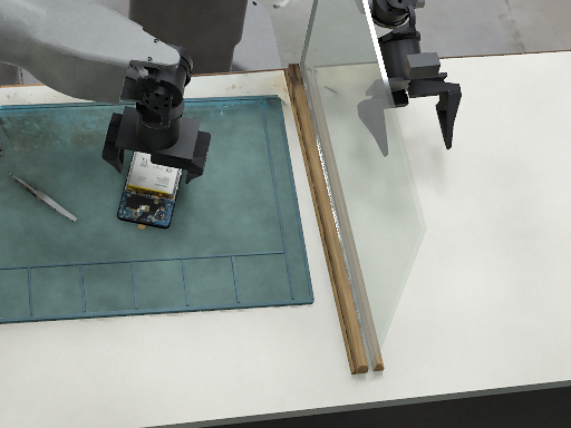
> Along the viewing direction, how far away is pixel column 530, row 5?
approximately 355cm
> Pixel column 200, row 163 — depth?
approximately 204cm
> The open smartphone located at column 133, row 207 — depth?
approximately 210cm
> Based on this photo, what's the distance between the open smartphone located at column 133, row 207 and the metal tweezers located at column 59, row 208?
approximately 10cm
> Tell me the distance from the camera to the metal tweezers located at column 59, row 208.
approximately 208cm
